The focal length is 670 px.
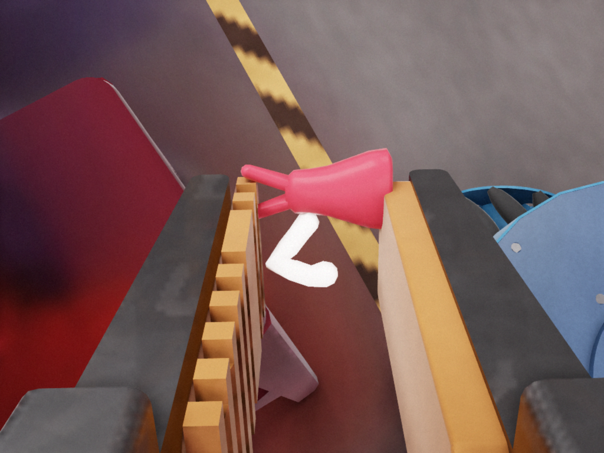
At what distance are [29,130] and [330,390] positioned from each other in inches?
23.38

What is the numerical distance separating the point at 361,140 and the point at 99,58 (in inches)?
17.79

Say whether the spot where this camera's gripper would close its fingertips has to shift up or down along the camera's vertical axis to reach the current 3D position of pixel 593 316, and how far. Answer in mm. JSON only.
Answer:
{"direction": "down", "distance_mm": 103}

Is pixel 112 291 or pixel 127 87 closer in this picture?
pixel 112 291

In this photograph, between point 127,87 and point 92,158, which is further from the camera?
point 127,87

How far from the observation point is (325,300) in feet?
3.386

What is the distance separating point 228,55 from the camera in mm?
1139

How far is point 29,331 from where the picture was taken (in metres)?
0.529

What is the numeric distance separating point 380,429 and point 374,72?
587 millimetres

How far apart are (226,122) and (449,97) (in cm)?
38.5

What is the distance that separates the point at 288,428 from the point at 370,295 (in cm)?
23.4

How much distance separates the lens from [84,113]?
0.588 metres

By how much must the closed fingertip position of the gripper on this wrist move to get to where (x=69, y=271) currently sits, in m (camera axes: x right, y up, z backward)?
(-0.190, -0.035, -0.472)

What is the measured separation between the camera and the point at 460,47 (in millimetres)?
1196

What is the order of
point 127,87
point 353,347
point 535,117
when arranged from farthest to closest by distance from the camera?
point 535,117, point 127,87, point 353,347

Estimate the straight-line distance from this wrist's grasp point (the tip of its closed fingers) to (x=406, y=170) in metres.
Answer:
1.057

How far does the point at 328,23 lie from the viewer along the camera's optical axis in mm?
1179

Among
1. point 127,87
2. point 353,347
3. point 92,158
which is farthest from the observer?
point 127,87

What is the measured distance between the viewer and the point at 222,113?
1.105 m

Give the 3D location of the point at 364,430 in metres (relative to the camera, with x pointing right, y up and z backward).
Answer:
(0.090, -0.296, -0.981)

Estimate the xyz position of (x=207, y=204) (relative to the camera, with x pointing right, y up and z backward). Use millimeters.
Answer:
(-9, 2, -65)

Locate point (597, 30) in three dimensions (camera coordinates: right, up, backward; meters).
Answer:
(0.544, 0.360, -1.240)

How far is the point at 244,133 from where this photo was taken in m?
1.099

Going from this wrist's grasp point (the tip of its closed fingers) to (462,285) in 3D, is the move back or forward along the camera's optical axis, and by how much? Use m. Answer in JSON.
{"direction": "back", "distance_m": 0.023}

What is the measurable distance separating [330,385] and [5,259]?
22.48 inches

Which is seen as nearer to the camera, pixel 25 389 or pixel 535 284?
pixel 25 389

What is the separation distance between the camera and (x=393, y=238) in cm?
6.0
